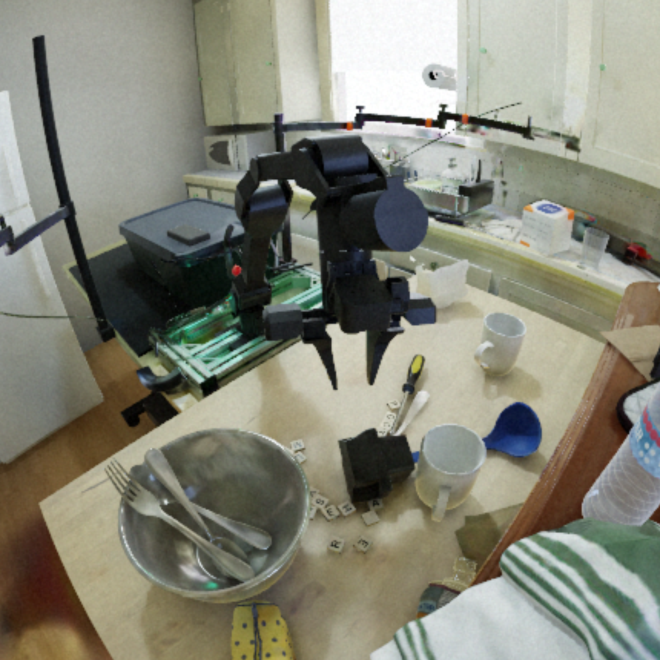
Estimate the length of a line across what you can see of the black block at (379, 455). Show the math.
Real size ≈ 9.3 cm
Opposite edges: (374, 428), (387, 495)
Size in pixels = √((387 - 374)² + (495 - 428)²) = 68 px
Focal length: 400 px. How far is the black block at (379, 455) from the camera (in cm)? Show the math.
Depth = focal length × real size / size in pixels = 400 × 9.3 / 68 = 54.7 cm
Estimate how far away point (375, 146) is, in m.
1.94
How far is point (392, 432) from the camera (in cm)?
60.4
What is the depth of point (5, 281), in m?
1.28
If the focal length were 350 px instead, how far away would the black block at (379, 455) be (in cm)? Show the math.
Depth = focal length × real size / size in pixels = 350 × 9.3 / 68 = 47.9 cm
